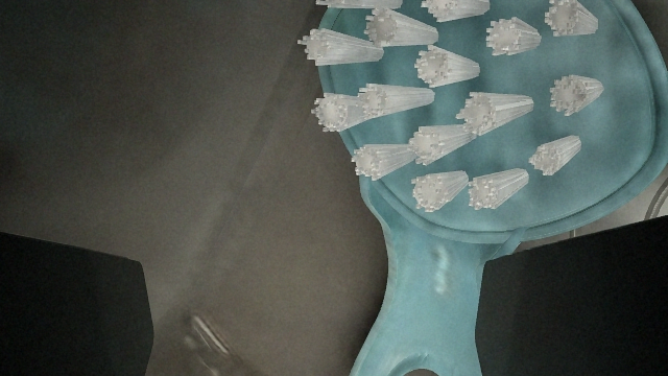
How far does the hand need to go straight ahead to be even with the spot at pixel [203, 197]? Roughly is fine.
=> 4 centimetres
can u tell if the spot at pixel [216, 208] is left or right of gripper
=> left
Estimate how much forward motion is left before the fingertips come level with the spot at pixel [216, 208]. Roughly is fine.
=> 4 centimetres
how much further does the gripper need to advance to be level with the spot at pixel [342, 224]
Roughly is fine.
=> 4 centimetres
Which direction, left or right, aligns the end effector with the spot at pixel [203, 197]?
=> left
